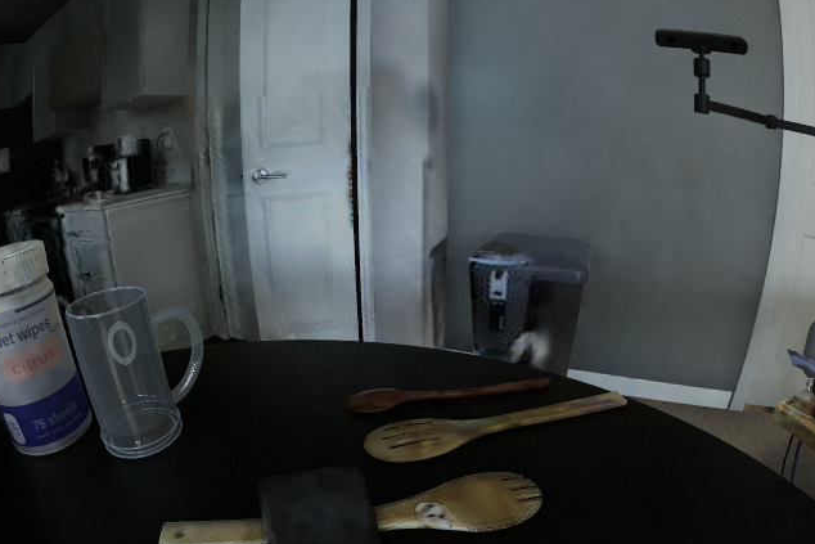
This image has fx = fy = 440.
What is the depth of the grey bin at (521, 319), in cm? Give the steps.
True size ≈ 37.1 cm
Edges: (469, 284), (579, 309)
Size in the image = √((579 - 469)² + (309 - 284)²) = 113 px
Depth = focal length × true size / size in the image = 440 × 37.1 / 113 = 144.5 cm
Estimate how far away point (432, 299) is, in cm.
185.7
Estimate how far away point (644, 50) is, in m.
1.342
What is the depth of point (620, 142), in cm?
150.7
